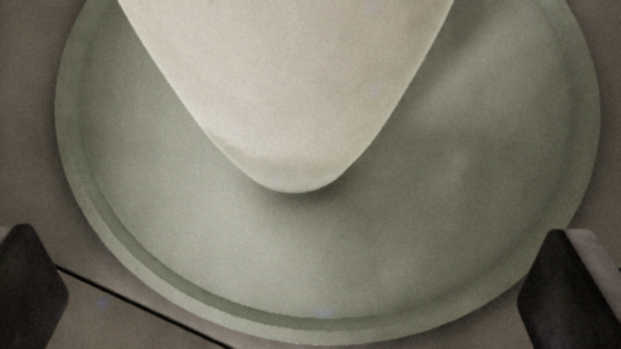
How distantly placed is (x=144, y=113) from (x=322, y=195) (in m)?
0.075

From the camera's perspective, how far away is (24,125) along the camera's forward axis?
0.560ft

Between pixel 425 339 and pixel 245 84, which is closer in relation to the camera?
pixel 245 84

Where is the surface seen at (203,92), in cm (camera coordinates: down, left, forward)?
(-1.6, 2.0, 8.3)

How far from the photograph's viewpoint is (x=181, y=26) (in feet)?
0.216

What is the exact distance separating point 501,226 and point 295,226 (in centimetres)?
7.1

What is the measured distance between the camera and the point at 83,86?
0.172 metres

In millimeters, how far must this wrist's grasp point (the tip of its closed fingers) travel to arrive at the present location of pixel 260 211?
67

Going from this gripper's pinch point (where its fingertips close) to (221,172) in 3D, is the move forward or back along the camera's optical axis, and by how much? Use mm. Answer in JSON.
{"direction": "forward", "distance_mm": 71}

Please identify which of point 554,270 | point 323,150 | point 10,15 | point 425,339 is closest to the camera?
point 554,270

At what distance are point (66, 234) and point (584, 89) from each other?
200 mm

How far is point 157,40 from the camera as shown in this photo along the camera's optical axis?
0.075 m

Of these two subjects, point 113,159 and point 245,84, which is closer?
point 245,84

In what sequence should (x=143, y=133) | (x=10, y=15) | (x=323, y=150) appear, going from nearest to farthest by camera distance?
(x=323, y=150) < (x=143, y=133) < (x=10, y=15)

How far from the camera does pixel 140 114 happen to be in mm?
168

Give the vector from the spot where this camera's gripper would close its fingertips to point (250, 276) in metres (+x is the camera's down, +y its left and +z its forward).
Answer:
(0.026, 0.016, 0.057)

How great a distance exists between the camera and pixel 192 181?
0.517ft

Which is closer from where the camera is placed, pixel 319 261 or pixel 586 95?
pixel 319 261

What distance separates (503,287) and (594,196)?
5.4cm

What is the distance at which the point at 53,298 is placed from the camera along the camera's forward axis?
7.9 centimetres

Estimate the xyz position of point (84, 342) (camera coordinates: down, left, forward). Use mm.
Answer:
(72, 97, 189)

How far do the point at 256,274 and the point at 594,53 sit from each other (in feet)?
0.539

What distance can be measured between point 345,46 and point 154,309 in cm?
11.6

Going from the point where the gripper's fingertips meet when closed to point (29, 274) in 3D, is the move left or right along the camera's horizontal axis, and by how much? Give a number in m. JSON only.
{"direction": "left", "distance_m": 0.042}

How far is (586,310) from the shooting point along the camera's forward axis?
0.062 metres

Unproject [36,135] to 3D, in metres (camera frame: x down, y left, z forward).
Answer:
(-0.015, 0.105, 0.169)

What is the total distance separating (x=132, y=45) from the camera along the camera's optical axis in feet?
0.589
